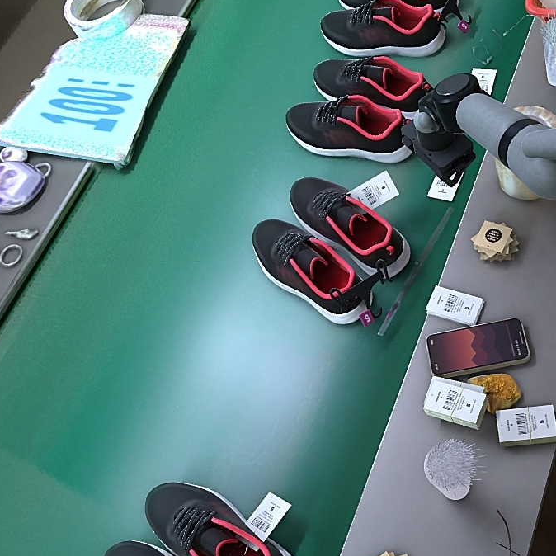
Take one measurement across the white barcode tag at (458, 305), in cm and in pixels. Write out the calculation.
Physical size ~ 8.0 cm
Opposite edges: (430, 297), (478, 311)
Size in pixels = sqrt((478 - 430)**2 + (311 - 297)**2) = 50 px
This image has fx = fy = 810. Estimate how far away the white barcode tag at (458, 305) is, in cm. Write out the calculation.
Distance = focal length * physical size / size in pixels = 810 * 8.0 / 50 = 129.6 cm
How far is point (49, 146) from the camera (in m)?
1.675
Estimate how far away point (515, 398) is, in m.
1.181
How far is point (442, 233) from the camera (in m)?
1.390
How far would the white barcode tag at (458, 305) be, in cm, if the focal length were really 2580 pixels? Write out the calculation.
Distance = focal length * physical size / size in pixels = 2580 * 8.0 / 50 = 412.8 cm
